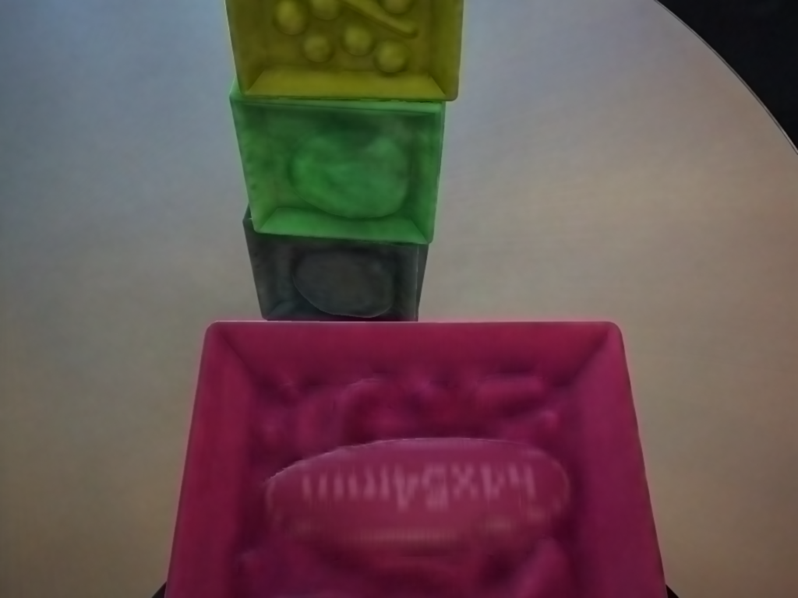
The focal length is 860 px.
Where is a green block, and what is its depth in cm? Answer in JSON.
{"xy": [346, 152], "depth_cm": 23.1}
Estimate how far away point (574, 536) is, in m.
0.099
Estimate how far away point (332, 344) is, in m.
0.110
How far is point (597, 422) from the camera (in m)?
0.104
